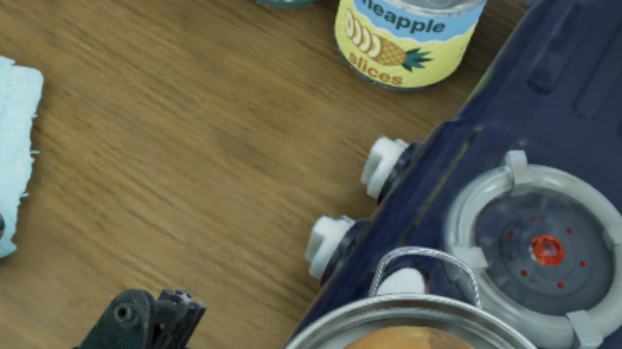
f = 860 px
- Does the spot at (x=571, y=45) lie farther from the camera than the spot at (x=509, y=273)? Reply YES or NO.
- YES.
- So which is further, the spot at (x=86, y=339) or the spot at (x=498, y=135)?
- The spot at (x=498, y=135).
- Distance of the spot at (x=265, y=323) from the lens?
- 34.7 centimetres.
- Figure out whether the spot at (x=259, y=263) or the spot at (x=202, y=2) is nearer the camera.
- The spot at (x=259, y=263).
